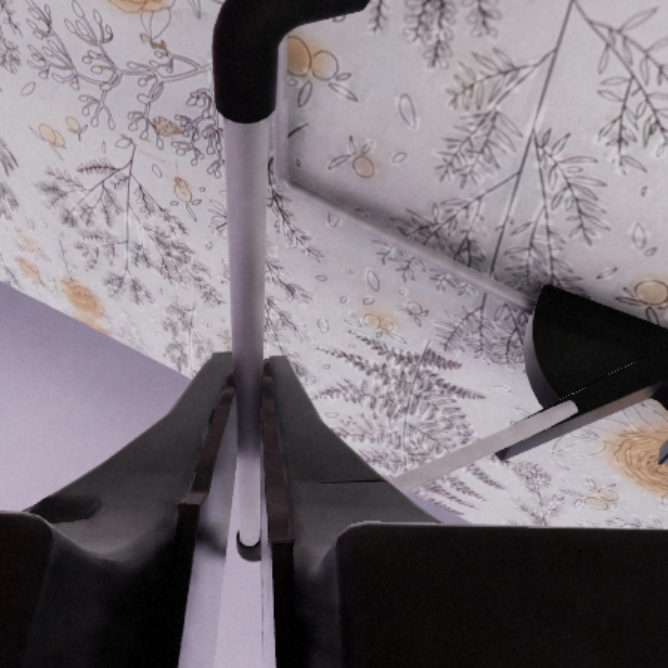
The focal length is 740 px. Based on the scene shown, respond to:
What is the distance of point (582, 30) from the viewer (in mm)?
184

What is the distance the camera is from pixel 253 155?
0.262 feet

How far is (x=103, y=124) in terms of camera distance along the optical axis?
292 mm

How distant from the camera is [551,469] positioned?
32.8 centimetres

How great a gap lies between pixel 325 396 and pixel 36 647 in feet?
1.11

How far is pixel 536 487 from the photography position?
0.34 meters

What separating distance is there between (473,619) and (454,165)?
21.1 centimetres

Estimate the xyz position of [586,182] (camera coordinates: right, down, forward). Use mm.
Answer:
(72, -44, 216)

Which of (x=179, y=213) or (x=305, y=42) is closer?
(x=305, y=42)

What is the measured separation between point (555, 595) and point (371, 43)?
202 mm

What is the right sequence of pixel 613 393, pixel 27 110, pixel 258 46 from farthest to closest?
1. pixel 27 110
2. pixel 613 393
3. pixel 258 46

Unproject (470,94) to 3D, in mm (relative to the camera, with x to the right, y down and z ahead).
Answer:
(39, -68, 210)

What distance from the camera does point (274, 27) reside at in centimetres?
6.7

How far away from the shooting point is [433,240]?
25.9 centimetres

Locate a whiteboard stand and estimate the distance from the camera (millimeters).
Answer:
[597, 341], 235 millimeters

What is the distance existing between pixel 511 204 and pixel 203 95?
0.11 m

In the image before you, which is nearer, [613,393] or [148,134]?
[613,393]

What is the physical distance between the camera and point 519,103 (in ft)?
0.68
